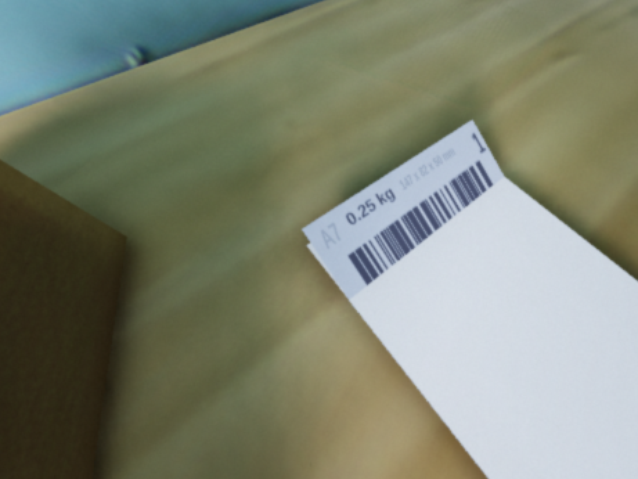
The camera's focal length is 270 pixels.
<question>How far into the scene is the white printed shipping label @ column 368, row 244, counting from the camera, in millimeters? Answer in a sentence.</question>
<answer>The white printed shipping label @ column 368, row 244 sits about 81 mm away.</answer>
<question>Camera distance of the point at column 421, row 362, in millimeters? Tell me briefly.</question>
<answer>Close to 69 mm.</answer>
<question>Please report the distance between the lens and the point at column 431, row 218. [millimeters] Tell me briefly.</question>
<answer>84 mm, roughly.</answer>
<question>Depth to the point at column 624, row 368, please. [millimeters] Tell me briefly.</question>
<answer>Depth: 61 mm.</answer>
